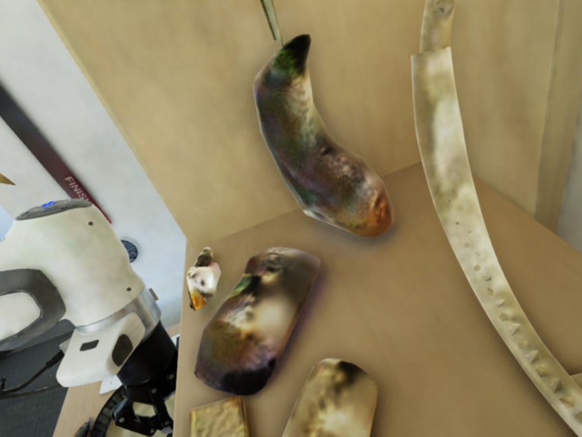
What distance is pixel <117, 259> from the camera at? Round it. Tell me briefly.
Pixel <117, 259> sits about 40 cm away.
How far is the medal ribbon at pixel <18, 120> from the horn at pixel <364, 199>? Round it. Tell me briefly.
It comes to 74 cm.
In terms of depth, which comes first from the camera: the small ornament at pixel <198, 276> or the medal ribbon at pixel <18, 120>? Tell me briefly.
It's the small ornament.
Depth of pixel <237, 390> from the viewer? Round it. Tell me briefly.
Depth: 18 cm.
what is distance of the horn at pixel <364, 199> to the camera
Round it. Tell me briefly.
The depth is 22 cm.
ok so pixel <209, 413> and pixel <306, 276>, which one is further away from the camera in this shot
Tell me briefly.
Pixel <306, 276> lies farther out.
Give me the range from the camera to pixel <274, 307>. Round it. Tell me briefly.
Pixel <274, 307> sits about 20 cm away.
